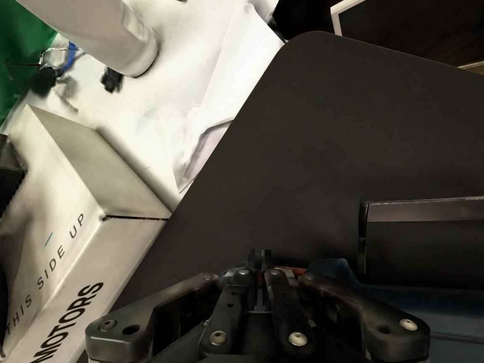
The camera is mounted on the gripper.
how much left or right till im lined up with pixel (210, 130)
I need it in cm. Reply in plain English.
Seen from the wrist camera, pixel (210, 130) is offset from the fingertips by 7.9 cm to the left.
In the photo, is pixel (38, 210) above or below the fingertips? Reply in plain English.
In the photo, pixel (38, 210) is above the fingertips.
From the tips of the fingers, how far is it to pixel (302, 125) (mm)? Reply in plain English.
The distance separating pixel (302, 125) from the fingertips is 169 mm.
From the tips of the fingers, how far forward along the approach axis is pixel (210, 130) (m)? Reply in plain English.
Counting only the direction the gripper points, pixel (210, 130) is ahead of the jaw tips by 0.193 m.
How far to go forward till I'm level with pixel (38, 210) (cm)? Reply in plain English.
Projected onto the approach axis, the distance from the fingertips to pixel (38, 210) comes to 13.6 cm.
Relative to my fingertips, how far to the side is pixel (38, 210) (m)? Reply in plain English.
The arm's lateral step to align the jaws with pixel (38, 210) is 0.294 m to the left.
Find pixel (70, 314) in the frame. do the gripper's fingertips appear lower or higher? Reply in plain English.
In the frame, the gripper's fingertips appear higher than pixel (70, 314).
